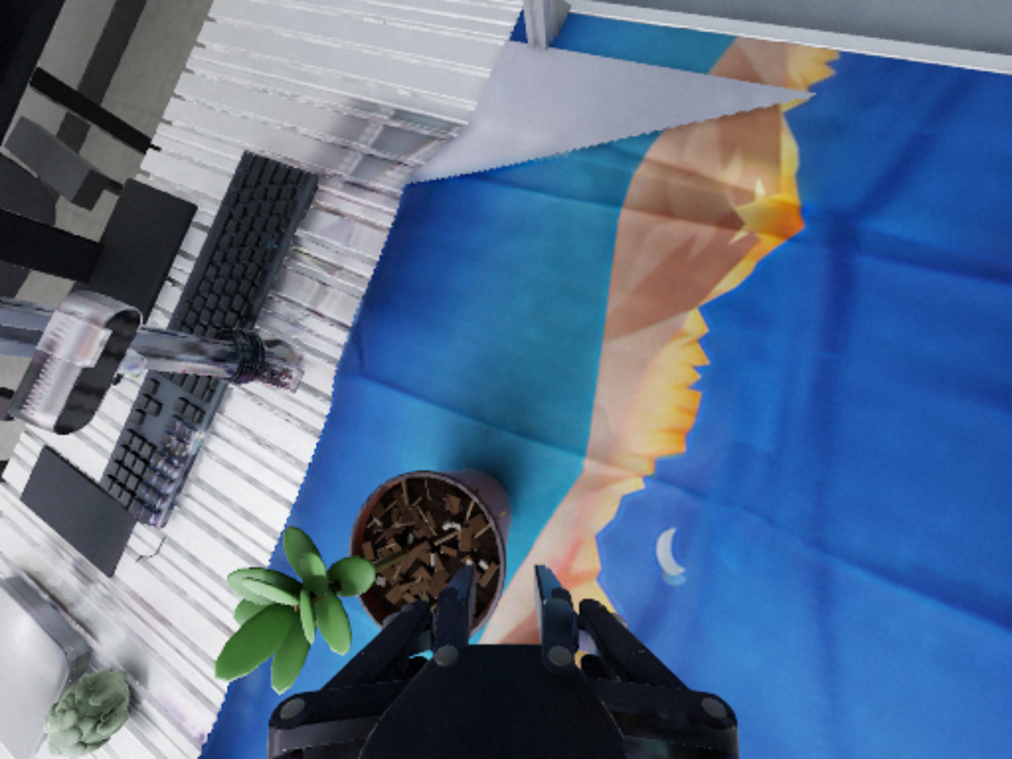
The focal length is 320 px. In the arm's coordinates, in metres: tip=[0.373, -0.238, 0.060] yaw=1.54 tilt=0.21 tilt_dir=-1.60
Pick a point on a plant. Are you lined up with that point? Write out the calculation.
Plant: at (418, 520)
Going straight down, the gripper lands at: (531, 514)
Gap right in the picture ≈ -0.066 m
Gap up in the picture ≈ 0.021 m
Picture right, in the arm's axes = (cos(yaw), sin(yaw)) = (cos(1.54), sin(1.54)) = (0.031, 1.000)
Picture up, in the arm's axes = (-sin(yaw), cos(yaw)) = (-1.000, 0.031)
Move = gap right × picture right + gap up × picture up = -0.066 × (0.031, 1.000) + 0.021 × (-1.000, 0.031) = (-0.023, -0.065) m
Target = tip + move = (0.373, -0.238) + (-0.023, -0.065) = (0.350, -0.303) m
Length of the move = √((-0.023)² + (-0.065)²) = 0.069 m
Lined up (within 0.02 m)? 0.069 ≥ 0.02, so no
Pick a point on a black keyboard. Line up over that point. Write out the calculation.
Black keyboard: at (253, 263)
Going straight down, the gripper lands at: (531, 514)
Gap right in the picture ≈ -0.321 m
Gap up in the picture ≈ 0.267 m
Picture right, in the arm's axes = (cos(yaw), sin(yaw)) = (cos(1.54), sin(1.54)) = (0.031, 1.000)
Picture up, in the arm's axes = (-sin(yaw), cos(yaw)) = (-1.000, 0.031)
Move = gap right × picture right + gap up × picture up = -0.321 × (0.031, 1.000) + 0.267 × (-1.000, 0.031) = (-0.277, -0.313) m
Target = tip + move = (0.373, -0.238) + (-0.277, -0.313) = (0.096, -0.551) m
Length of the move = √((-0.277)² + (-0.313)²) = 0.418 m
Lined up to begin with (within 0.02 m)? 0.418 ≥ 0.02, so no
